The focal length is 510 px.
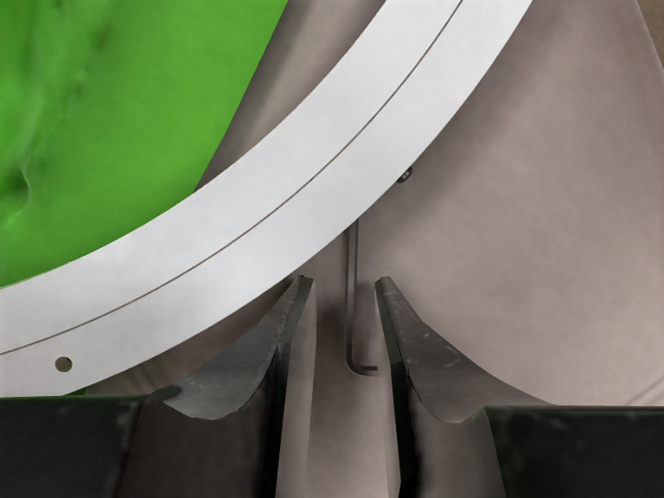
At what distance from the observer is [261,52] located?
140mm

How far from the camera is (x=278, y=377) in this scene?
0.10 meters

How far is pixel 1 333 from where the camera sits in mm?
116

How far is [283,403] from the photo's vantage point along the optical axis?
3.58 inches

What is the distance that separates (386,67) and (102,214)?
0.296 feet

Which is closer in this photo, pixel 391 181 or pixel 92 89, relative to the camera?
pixel 391 181

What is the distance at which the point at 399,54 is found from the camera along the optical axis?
115 millimetres

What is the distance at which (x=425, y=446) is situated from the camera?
7.0 centimetres

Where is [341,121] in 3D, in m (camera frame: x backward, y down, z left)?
(-0.116, -0.029, -0.002)

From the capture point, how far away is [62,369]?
12.0 centimetres

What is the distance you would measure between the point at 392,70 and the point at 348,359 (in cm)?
8.7

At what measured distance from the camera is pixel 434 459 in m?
0.06

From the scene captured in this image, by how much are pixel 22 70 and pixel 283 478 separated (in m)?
0.15

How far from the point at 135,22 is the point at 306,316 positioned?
0.317 ft

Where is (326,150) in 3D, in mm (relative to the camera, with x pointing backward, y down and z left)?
(-117, -22, 1)

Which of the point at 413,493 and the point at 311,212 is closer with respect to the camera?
the point at 413,493

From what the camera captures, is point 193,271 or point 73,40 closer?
point 193,271
